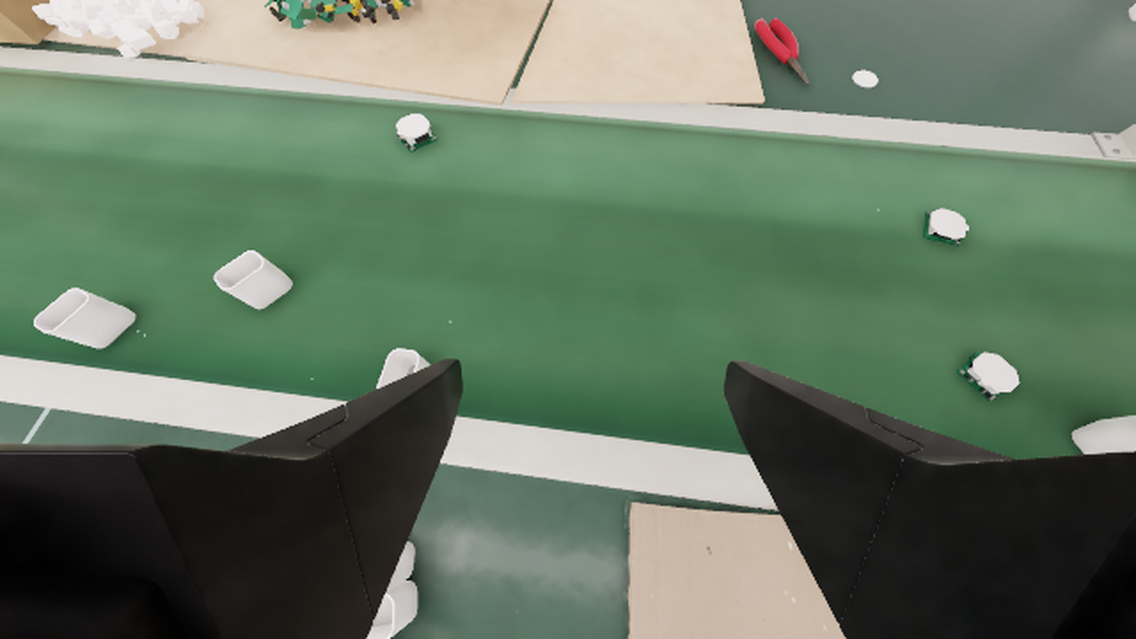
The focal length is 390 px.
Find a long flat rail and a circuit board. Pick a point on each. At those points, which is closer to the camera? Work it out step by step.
Long flat rail: pixel (615, 471), depth ≈ 32.4 cm
Circuit board: pixel (943, 226), depth ≈ 41.0 cm
Depths: 32.4 < 41.0
Closer to the camera: long flat rail
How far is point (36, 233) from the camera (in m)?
0.431
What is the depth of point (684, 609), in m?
0.281
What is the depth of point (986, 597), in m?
0.047
